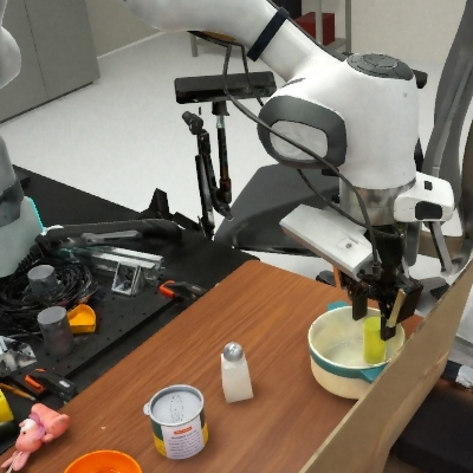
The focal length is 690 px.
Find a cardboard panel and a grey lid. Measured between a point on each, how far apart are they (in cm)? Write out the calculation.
Cardboard panel: pixel (384, 422), depth ≈ 78.9 cm
Grey lid: pixel (164, 402), depth ≈ 82.1 cm
Difference across the image ≈ 25.8 cm
Depth difference = 82.1 − 78.9 = 3.2 cm
Distance = √(difference across the image² + depth difference²) = √(25.8² + 3.2²) = 26.0 cm
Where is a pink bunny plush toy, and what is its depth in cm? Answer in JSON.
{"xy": [39, 428], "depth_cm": 82.9}
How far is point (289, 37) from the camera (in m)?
0.83
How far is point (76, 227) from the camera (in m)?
1.19
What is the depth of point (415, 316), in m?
1.01
